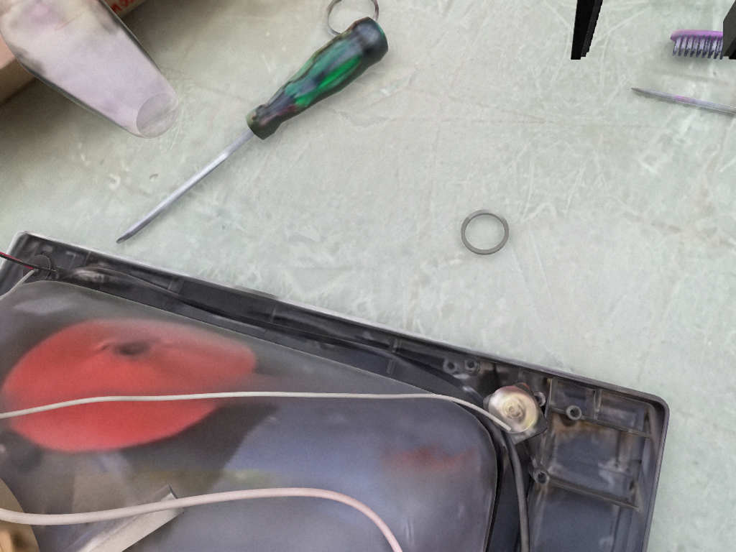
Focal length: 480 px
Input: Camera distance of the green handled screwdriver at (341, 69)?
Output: Around 34.5 centimetres.
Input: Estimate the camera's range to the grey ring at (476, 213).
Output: About 31.4 centimetres from the camera.
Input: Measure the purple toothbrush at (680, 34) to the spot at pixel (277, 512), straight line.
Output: Approximately 35.6 centimetres.
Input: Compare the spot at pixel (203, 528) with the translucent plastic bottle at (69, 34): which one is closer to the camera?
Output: Closer: the spot at pixel (203, 528)
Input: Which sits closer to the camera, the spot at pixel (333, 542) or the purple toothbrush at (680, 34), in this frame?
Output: The spot at pixel (333, 542) is the nearer one.
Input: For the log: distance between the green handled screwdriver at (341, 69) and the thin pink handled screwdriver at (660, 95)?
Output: 21.0 centimetres
